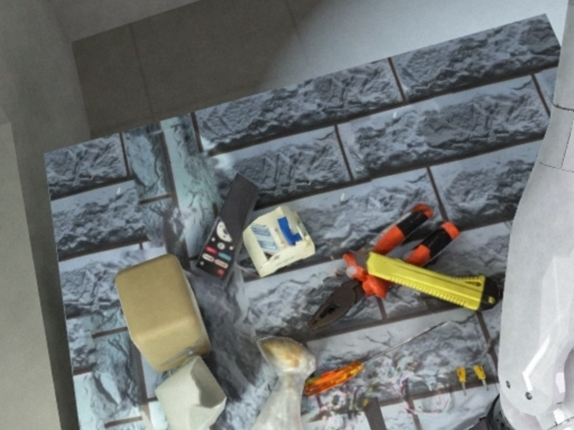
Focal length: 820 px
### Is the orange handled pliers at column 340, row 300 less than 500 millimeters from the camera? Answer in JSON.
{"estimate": false}

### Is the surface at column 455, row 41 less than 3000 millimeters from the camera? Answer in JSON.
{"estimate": true}

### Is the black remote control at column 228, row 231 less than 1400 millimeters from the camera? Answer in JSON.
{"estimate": true}

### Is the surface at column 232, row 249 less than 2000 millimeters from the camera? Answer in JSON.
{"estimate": true}

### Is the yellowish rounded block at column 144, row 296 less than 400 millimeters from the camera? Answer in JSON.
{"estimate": false}

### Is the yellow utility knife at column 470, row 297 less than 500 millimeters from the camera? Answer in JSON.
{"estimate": false}

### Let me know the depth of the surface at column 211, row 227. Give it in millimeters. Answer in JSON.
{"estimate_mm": 1041}

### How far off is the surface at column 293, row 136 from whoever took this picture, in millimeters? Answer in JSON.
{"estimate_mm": 1092}

